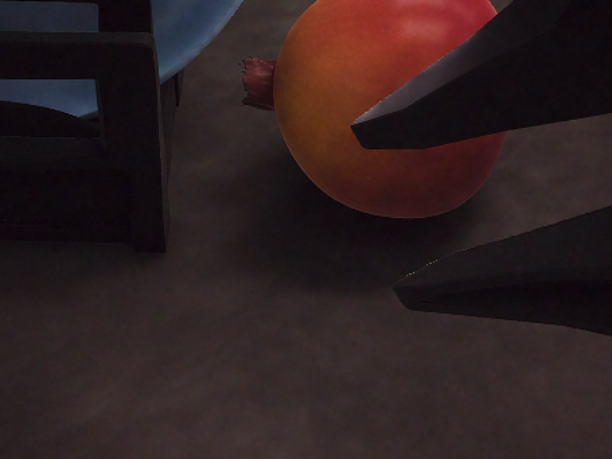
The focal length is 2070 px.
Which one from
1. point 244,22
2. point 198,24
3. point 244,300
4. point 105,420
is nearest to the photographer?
point 105,420

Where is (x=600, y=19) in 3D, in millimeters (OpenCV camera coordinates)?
(71, -50, 495)

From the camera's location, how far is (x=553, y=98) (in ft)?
1.69

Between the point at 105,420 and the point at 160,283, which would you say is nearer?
the point at 105,420

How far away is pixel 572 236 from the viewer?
46.6 centimetres

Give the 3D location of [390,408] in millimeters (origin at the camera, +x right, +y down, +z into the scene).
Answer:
(24, 51, 591)

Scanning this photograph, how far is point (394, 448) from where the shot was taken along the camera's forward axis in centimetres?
57.8

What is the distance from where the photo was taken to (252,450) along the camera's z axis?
1.900ft

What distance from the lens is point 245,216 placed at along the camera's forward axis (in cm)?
65.8

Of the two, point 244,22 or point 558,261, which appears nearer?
point 558,261

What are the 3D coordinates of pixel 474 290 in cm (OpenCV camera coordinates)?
(4.0, 1.4, 48.8)

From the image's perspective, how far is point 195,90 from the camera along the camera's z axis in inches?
27.99

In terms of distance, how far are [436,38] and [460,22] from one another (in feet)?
0.04

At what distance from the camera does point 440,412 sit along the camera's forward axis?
58.9 centimetres

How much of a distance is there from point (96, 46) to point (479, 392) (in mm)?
149

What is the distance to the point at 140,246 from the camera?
0.64 metres

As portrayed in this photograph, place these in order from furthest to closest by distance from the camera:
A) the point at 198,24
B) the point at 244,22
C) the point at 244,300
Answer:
the point at 244,22
the point at 198,24
the point at 244,300

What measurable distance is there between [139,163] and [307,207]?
6.5 cm

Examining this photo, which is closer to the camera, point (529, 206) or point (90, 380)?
point (90, 380)

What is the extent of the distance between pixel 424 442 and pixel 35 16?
0.21 m

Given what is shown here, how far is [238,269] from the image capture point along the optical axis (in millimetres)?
638

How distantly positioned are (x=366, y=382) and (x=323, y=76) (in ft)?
0.30
